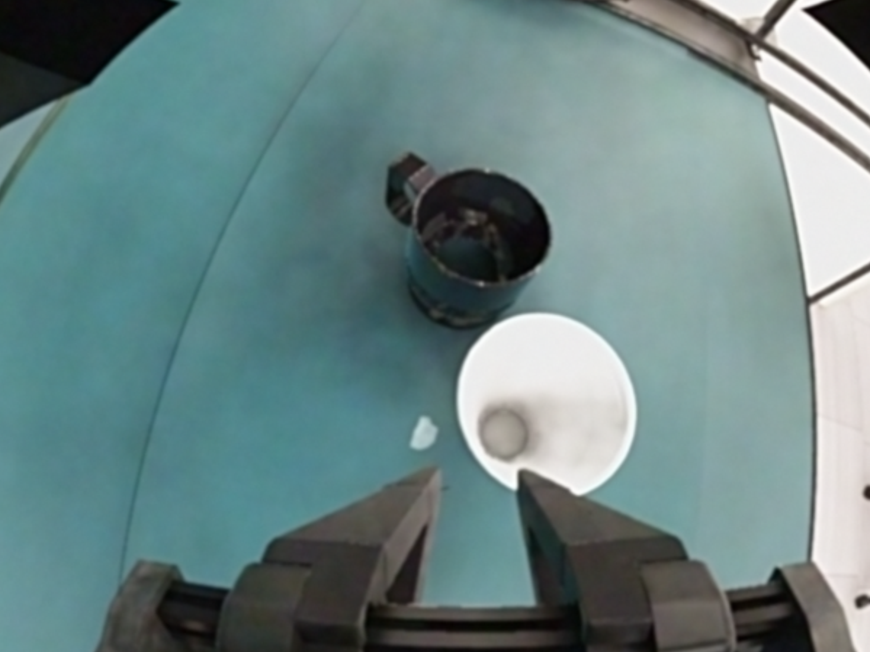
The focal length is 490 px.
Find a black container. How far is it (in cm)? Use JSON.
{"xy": [504, 231], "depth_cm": 28.4}
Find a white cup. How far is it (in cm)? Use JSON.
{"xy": [527, 375], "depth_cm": 25.8}
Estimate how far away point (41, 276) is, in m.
0.22
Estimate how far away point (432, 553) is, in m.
0.25
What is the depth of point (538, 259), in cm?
25.9
